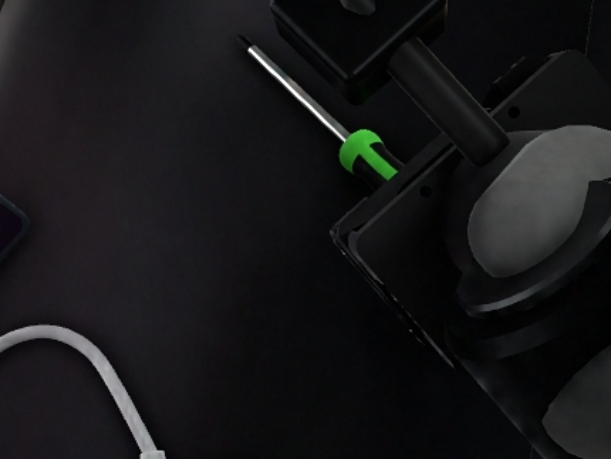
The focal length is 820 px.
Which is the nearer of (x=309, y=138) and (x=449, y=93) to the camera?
(x=449, y=93)

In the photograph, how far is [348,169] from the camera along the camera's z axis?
41.1cm

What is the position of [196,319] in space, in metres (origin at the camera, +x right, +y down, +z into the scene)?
(-0.056, 0.046, 0.415)

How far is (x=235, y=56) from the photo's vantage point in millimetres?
471

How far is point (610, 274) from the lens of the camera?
0.15 m

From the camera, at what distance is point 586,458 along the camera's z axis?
0.540 feet

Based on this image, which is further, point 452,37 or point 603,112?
point 452,37

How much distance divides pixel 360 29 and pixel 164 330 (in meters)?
0.22

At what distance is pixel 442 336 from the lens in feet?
0.92

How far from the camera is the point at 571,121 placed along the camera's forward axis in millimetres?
281

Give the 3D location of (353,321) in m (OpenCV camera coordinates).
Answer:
(0.023, 0.044, 0.394)

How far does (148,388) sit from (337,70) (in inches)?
8.69

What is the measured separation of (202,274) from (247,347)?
0.05m

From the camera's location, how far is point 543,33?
0.43m

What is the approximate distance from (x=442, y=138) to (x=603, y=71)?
15.4cm

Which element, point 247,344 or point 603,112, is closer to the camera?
point 603,112

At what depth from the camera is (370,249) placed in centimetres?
27.4

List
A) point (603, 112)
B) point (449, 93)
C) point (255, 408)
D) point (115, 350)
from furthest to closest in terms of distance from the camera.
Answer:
point (115, 350) > point (255, 408) > point (603, 112) > point (449, 93)

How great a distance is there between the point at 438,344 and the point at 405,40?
0.337ft

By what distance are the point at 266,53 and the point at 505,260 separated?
0.32 meters

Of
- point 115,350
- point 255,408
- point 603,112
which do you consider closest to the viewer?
point 603,112

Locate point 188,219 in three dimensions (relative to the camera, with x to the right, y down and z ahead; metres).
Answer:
(-0.063, -0.005, 0.438)

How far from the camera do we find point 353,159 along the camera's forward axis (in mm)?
404
